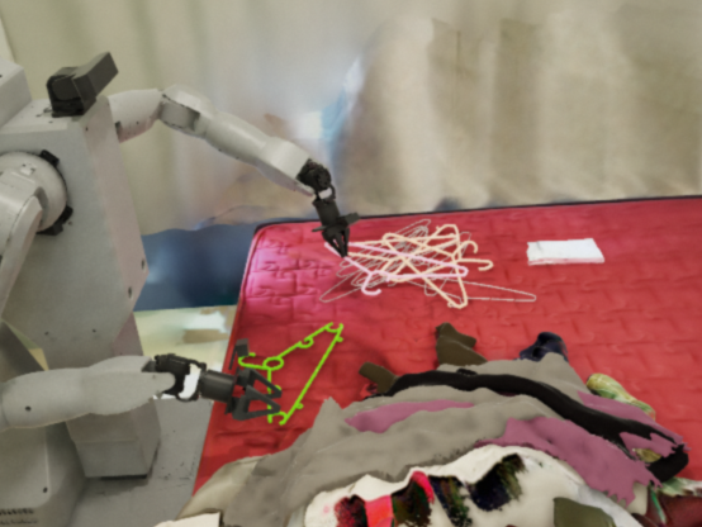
**Question:** camera-to-surface at (76, 521) minus camera-to-black garment at pixel (678, 460)?
**Answer:** 36 cm

**Question:** Which is nearer to us in this shot, the grey garment at pixel (309, 456) or the white packet at pixel (583, 251)?
**Answer:** The grey garment

**Question:** Estimate how far from the lens the surface at (115, 511) is.
**Answer:** 183 cm

**Question:** distance from camera to the surface at (535, 250)?
**Answer:** 232 cm

